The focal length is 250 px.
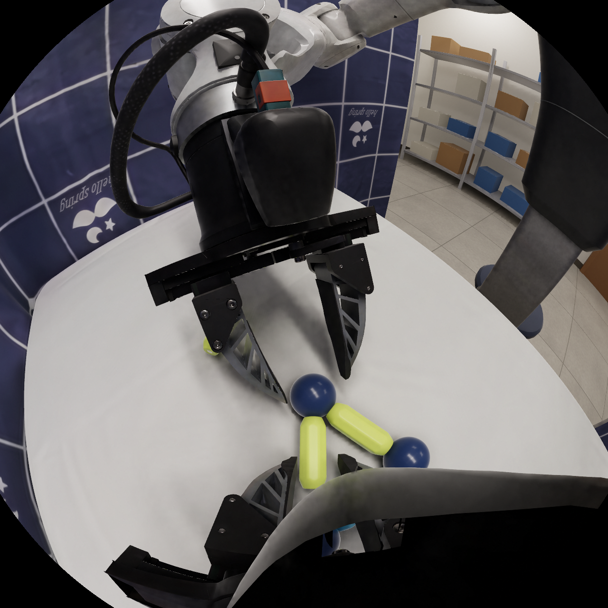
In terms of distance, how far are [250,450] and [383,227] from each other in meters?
0.33

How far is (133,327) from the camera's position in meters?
0.23

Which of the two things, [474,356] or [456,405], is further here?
[474,356]

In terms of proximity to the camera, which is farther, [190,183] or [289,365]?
[289,365]

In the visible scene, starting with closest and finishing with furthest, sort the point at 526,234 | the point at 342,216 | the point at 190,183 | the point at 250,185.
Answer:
1. the point at 250,185
2. the point at 190,183
3. the point at 342,216
4. the point at 526,234

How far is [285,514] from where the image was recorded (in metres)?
0.07

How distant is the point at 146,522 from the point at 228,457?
10.0cm

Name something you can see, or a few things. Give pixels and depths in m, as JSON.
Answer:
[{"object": "dark blue ball", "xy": [312, 393], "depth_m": 0.160}, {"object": "yellow-green stick", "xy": [352, 424], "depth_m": 0.153}]

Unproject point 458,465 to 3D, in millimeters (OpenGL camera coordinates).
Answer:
(129, -135, -146)

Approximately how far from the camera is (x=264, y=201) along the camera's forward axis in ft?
0.24

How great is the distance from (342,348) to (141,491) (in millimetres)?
204

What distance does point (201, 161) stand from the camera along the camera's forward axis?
10.1cm

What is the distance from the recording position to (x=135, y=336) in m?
0.22

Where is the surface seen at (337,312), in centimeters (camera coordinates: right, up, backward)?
(2.1, -0.5, -15.2)

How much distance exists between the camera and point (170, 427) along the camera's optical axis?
169 millimetres

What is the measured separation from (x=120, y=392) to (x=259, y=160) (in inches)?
9.47

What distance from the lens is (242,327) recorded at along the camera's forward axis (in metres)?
0.14

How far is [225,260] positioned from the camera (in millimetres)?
130
